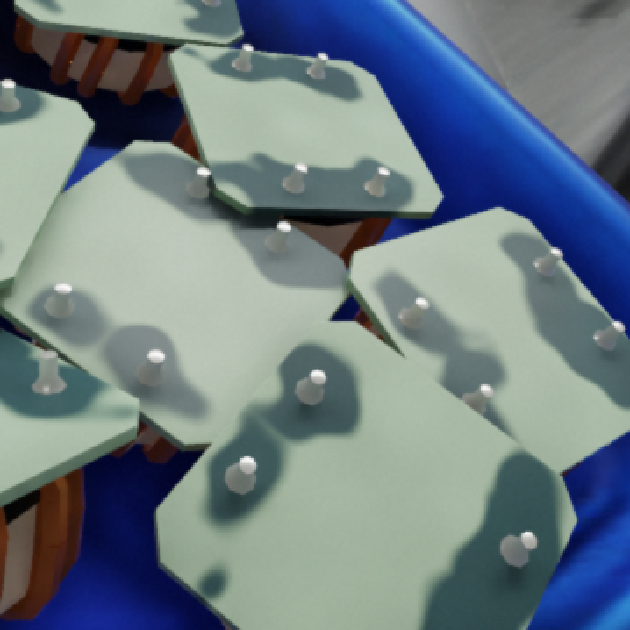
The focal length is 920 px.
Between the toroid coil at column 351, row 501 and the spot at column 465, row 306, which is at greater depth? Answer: the spot at column 465, row 306
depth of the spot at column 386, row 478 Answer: about 10.0 centimeters
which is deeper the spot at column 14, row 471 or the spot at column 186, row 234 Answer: the spot at column 186, row 234
